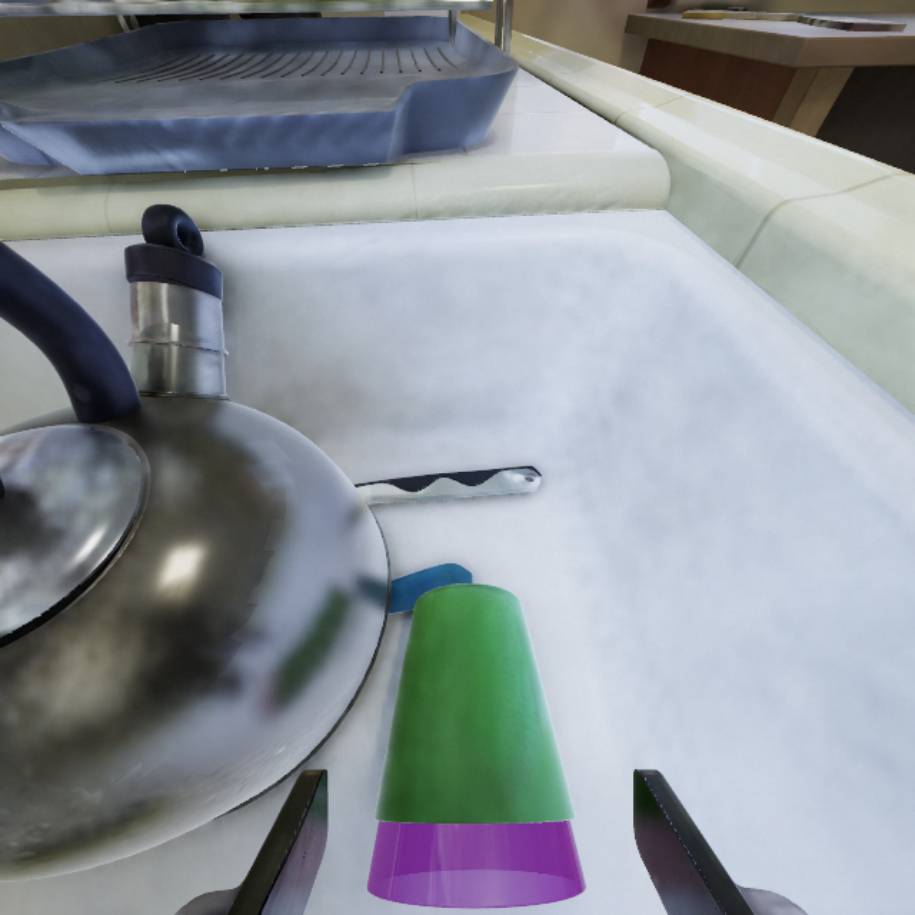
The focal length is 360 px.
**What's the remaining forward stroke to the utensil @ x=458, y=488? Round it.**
Around 15 cm.

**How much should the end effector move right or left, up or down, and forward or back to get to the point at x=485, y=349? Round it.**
Right 1 cm, then up 17 cm, then forward 11 cm.

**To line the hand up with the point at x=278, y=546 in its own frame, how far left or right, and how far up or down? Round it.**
Left 7 cm, then up 6 cm.

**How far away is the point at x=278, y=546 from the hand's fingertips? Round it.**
Around 10 cm.

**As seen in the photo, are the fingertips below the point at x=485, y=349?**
Yes.

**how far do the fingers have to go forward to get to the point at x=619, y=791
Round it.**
Around 6 cm.

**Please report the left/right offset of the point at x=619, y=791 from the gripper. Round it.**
Right 7 cm.

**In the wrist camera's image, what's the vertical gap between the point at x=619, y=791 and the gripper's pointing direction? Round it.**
Down 6 cm.

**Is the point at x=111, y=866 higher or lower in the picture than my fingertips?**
Lower.

